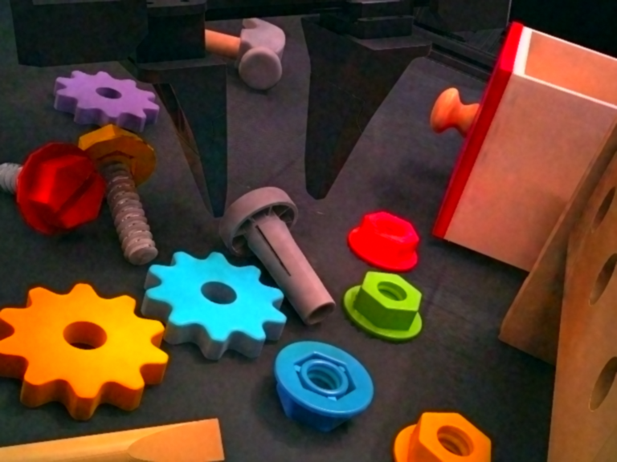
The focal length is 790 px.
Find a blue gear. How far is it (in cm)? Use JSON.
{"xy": [208, 322], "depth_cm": 27.4}
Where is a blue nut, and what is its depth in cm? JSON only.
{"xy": [328, 374], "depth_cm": 27.1}
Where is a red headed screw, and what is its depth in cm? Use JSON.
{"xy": [63, 184], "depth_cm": 28.9}
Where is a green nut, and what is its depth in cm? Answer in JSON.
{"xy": [380, 292], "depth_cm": 33.1}
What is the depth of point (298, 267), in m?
0.307
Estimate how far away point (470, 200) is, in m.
0.380
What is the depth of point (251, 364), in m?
0.278
